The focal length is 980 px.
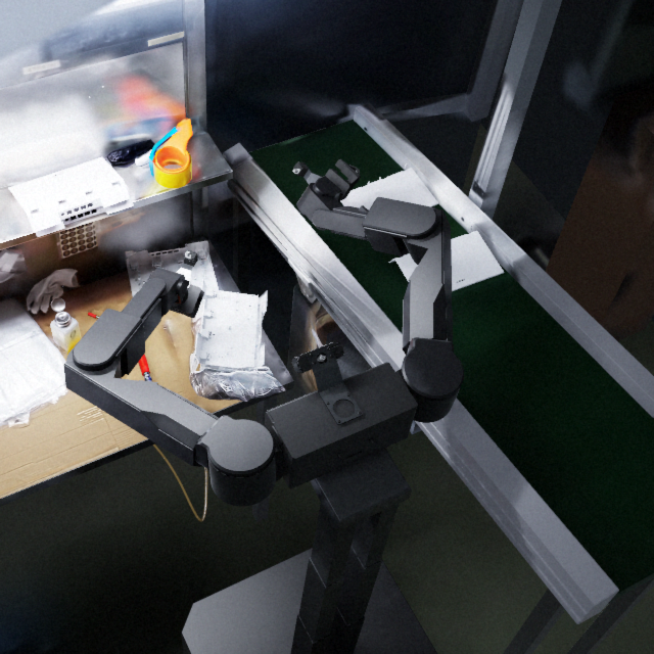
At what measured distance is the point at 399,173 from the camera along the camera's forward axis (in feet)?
8.32

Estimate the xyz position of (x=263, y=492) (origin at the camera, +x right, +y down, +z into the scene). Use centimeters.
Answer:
(-11.4, 29.6, 175.4)

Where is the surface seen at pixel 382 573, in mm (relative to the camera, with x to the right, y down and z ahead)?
(161, 712, 2828)

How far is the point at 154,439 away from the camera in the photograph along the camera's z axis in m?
1.81

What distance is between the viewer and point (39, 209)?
7.012ft

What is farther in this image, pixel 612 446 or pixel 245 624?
pixel 245 624

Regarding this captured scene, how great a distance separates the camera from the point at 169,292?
6.834 ft

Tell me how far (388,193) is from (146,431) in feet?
3.27

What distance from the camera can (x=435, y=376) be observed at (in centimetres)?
184.7

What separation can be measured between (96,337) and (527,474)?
2.894 feet

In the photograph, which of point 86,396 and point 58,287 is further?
point 58,287

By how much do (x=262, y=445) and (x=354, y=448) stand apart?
18.3cm

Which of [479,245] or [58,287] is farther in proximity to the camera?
[58,287]

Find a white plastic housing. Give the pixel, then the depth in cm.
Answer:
(225, 324), 246.5 cm

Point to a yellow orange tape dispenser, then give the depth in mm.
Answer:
[179, 139], 2305 mm

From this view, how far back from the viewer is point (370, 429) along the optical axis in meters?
1.78

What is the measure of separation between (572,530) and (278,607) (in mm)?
1161

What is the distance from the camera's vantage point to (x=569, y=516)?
185.3 cm

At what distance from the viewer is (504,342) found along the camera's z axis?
216.6 centimetres
